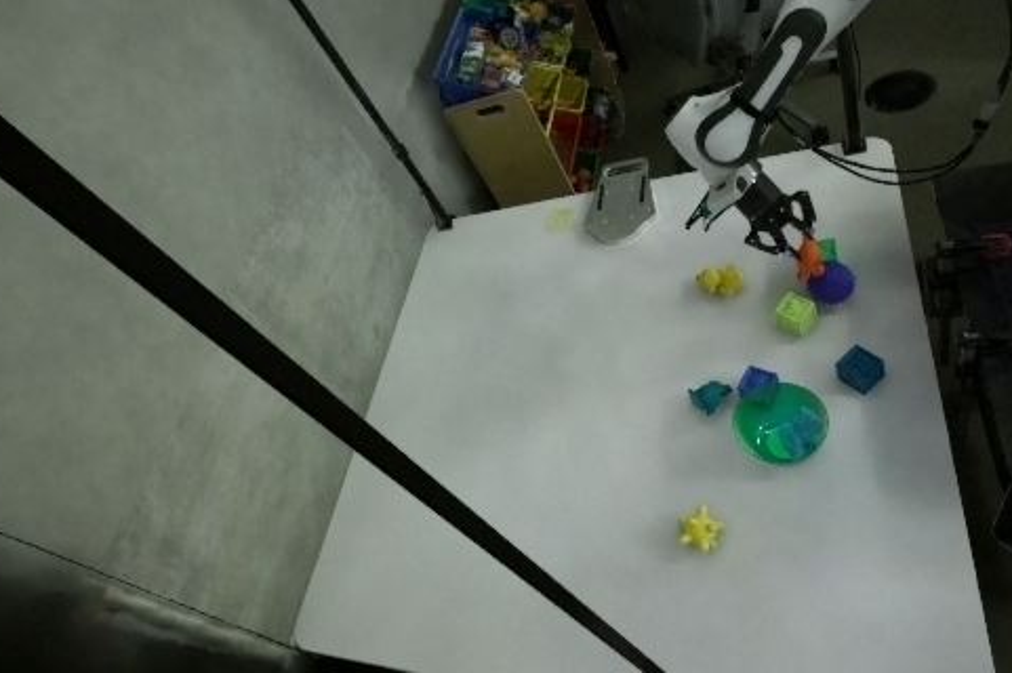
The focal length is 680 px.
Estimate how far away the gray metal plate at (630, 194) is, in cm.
173.7
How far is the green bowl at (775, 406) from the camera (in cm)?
114.6
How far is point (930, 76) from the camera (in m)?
2.35
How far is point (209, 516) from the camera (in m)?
1.30
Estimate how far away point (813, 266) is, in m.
1.22
